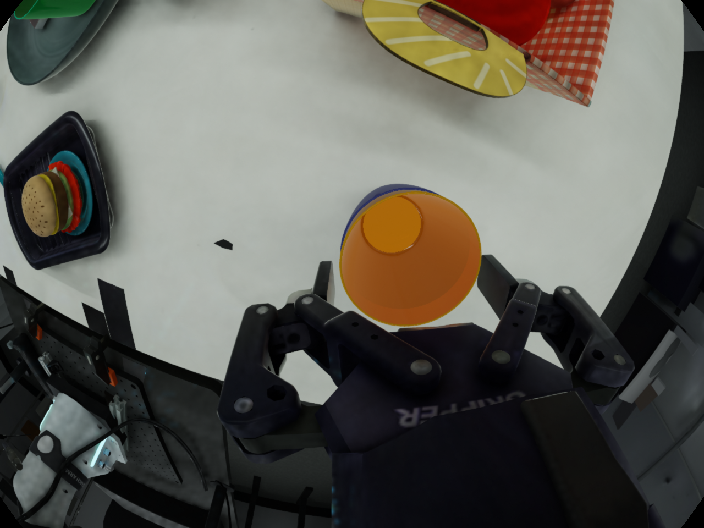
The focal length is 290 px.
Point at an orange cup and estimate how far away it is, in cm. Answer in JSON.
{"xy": [400, 253], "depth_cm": 22.9}
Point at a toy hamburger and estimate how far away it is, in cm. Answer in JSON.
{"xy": [45, 208], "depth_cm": 16.2}
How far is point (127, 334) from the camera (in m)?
0.306
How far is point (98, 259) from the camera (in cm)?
25.7
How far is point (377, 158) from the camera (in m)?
0.218
